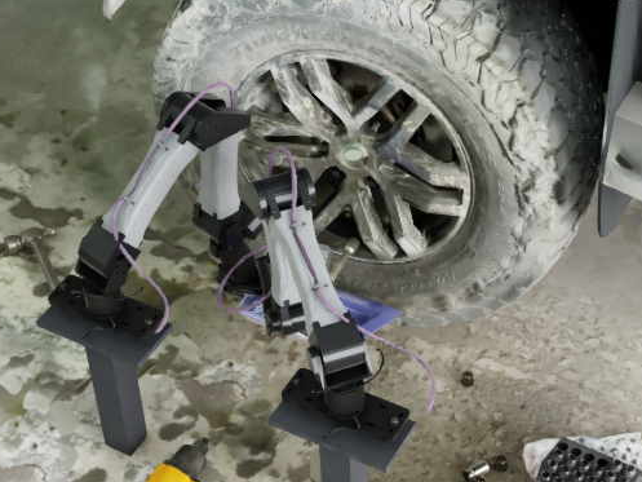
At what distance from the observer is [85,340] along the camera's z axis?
99.24 inches

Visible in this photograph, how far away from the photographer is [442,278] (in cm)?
277.9

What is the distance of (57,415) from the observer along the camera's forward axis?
2819 millimetres

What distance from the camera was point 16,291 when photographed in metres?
3.06

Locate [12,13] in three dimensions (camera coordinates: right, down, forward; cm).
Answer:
(-77.5, -57.1, 378.5)

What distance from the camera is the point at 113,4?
275.2cm

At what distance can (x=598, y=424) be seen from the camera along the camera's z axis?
2.75m

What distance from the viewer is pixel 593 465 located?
263.9 centimetres

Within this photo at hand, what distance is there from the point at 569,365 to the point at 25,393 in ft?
3.40

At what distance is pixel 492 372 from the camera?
9.366 feet

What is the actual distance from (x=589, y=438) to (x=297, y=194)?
77.3cm

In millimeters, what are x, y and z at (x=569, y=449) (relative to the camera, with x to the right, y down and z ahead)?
(443, 372, 2688)

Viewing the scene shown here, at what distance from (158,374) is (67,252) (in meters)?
0.41

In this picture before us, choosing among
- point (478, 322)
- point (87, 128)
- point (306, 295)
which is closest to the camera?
point (306, 295)

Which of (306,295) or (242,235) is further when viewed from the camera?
(242,235)

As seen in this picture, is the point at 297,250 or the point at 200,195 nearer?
the point at 297,250

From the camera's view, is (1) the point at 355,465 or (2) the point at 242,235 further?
(2) the point at 242,235

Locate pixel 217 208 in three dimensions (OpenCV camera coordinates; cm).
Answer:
(-17.9, -5.6, 260.3)

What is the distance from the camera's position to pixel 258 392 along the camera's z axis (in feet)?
9.32

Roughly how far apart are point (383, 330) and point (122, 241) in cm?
69.9

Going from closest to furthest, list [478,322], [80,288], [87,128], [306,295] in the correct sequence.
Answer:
[306,295]
[80,288]
[478,322]
[87,128]

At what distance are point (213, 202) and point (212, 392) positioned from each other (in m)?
0.43

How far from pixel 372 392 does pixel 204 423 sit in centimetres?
32.0
